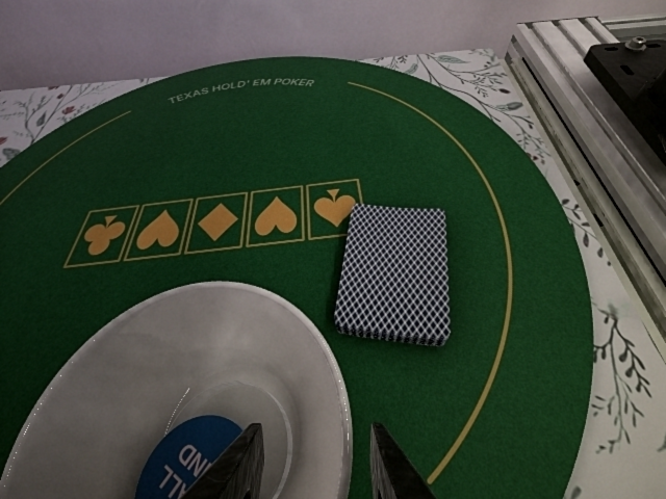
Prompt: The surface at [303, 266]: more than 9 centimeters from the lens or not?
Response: yes

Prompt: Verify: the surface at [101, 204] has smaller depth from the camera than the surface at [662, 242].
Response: no

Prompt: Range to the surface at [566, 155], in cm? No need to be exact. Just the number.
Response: 28

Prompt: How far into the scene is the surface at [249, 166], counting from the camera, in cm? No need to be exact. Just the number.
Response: 26

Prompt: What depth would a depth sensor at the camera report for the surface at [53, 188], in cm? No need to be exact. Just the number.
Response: 27

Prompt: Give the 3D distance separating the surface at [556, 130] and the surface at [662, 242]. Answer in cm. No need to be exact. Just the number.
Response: 14

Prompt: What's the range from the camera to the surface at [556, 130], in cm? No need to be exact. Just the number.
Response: 29

